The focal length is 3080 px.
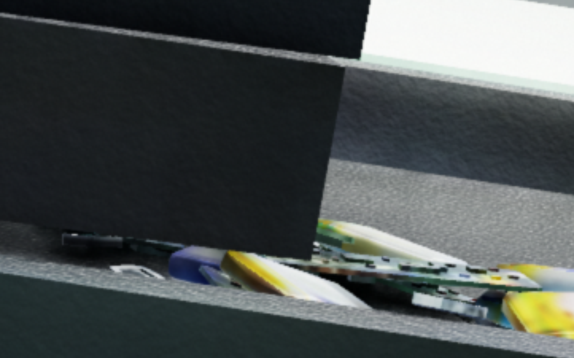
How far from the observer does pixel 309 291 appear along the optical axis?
53.1 cm

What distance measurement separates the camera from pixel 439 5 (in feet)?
4.53

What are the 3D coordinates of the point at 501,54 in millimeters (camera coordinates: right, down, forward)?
(87, -51, 1253)

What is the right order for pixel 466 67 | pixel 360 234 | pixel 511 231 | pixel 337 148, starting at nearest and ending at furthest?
pixel 360 234
pixel 511 231
pixel 337 148
pixel 466 67

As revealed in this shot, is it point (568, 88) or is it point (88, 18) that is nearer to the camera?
point (88, 18)

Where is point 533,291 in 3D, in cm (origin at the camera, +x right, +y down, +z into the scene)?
(4.5, 2.1, 55.8)

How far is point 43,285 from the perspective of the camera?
1.517ft

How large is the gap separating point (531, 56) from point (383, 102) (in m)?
0.53

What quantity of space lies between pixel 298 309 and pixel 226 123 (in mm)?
39

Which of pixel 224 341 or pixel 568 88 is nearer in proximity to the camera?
pixel 224 341

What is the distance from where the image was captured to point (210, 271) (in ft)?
1.84

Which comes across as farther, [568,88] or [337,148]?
[568,88]

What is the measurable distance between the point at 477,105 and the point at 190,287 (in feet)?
0.91

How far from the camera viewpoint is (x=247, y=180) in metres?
0.50

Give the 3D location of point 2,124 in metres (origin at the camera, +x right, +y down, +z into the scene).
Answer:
(-0.045, -0.009, 0.489)

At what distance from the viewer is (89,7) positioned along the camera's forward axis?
19.40 inches

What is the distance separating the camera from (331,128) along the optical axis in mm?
499

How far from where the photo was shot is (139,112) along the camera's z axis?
0.49 meters

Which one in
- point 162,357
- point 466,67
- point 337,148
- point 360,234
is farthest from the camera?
point 466,67

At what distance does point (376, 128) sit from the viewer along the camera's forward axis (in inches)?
29.10

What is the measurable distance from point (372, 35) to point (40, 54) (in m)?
0.76

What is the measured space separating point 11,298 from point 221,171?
0.05 metres

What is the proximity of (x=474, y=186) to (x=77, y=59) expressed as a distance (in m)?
0.26
